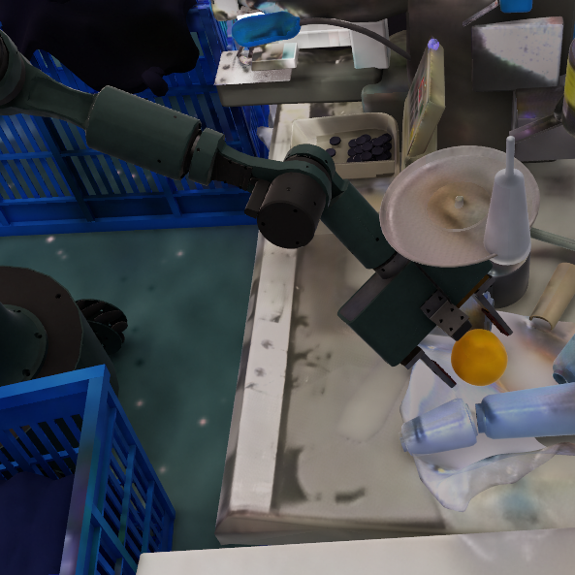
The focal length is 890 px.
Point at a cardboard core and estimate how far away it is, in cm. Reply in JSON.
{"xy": [568, 286], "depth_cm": 102.0}
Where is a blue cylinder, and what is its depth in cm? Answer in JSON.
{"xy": [572, 404], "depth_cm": 90.8}
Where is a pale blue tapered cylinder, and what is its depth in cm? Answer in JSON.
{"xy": [431, 435], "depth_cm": 92.2}
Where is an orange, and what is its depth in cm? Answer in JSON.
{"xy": [476, 355], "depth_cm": 95.3}
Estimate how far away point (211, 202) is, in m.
2.16
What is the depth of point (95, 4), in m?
1.67
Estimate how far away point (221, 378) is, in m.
1.95
